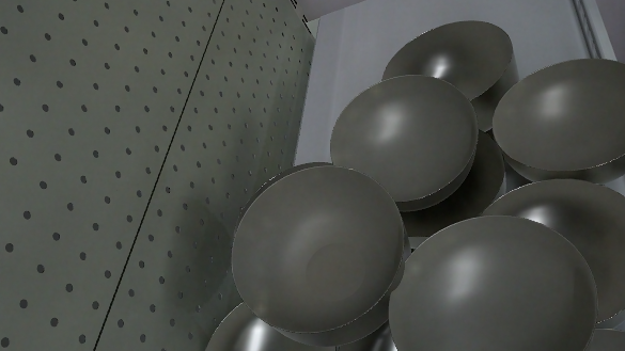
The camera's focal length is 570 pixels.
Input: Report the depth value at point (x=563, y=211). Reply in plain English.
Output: Approximately 45.3 centimetres.
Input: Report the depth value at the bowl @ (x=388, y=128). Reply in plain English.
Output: Approximately 53.4 centimetres.
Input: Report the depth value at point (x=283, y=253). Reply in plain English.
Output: Approximately 46.9 centimetres.
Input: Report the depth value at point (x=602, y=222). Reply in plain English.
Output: Approximately 43.5 centimetres.
